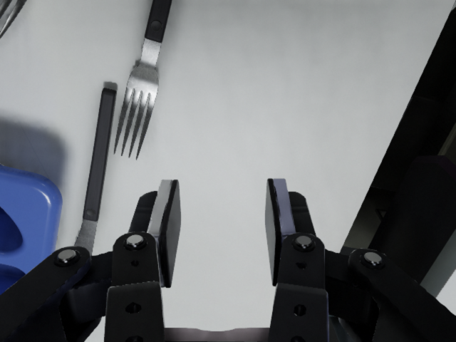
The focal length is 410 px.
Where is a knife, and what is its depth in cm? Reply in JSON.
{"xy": [100, 148], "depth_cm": 29.7}
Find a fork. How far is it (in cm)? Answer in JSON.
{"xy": [142, 76], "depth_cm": 27.9}
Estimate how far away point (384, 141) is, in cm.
31.8
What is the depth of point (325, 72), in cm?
28.8
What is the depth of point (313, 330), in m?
0.088
